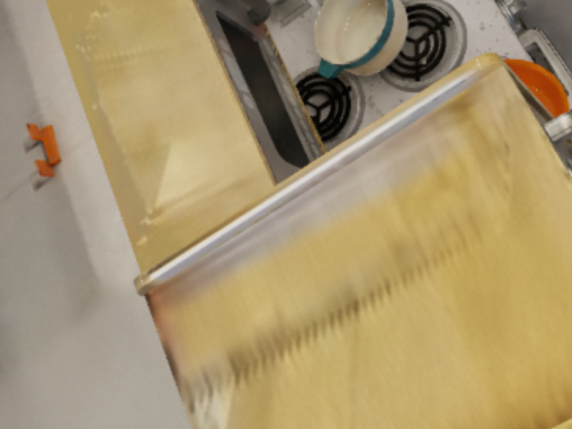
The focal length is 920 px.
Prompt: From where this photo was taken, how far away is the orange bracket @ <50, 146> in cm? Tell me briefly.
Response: Somewhere near 232.0 cm.

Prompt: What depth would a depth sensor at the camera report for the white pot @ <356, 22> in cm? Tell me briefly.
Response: Roughly 129.2 cm.

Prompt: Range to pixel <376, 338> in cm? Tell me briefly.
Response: Depth: 73.3 cm.

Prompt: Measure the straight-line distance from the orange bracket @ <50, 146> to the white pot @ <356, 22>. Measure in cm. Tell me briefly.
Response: approx 124.5 cm

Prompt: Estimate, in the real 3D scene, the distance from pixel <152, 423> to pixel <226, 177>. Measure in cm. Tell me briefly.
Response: Around 130.5 cm, point to point.

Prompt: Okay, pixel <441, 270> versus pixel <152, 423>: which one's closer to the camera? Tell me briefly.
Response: Closer: pixel <441, 270>

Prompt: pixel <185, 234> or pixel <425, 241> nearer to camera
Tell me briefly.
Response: Pretty sure it's pixel <425, 241>.

